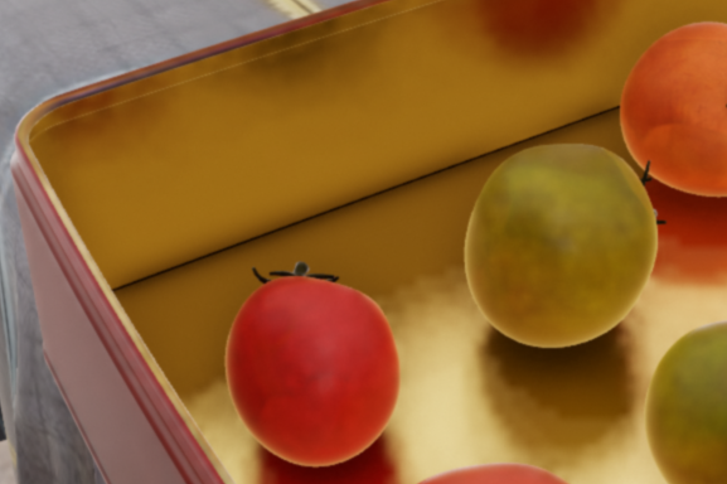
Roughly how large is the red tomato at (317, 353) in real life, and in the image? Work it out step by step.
Actual span ≈ 3.1 cm
Endpoints: (281, 458), (342, 284)
Apparent span = √((342 - 281)² + (458 - 284)²) = 184 px
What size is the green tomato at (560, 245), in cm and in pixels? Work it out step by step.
Actual span ≈ 3.9 cm
Endpoints: (534, 346), (588, 145)
Apparent span = √((588 - 534)² + (346 - 145)²) = 208 px
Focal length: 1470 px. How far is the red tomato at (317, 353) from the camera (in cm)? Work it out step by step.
Distance = focal length · actual span / apparent span = 1470 · 3.1 / 184 = 24.8 cm
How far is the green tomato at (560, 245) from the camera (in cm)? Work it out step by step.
Distance = focal length · actual span / apparent span = 1470 · 3.9 / 208 = 27.6 cm
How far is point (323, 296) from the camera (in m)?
0.25
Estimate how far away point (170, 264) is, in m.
0.31
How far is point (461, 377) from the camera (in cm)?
27.9
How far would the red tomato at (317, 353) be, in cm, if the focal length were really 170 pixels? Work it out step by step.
Distance = focal length · actual span / apparent span = 170 · 3.1 / 184 = 2.9 cm
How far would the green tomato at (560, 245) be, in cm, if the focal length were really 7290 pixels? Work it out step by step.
Distance = focal length · actual span / apparent span = 7290 · 3.9 / 208 = 136.7 cm
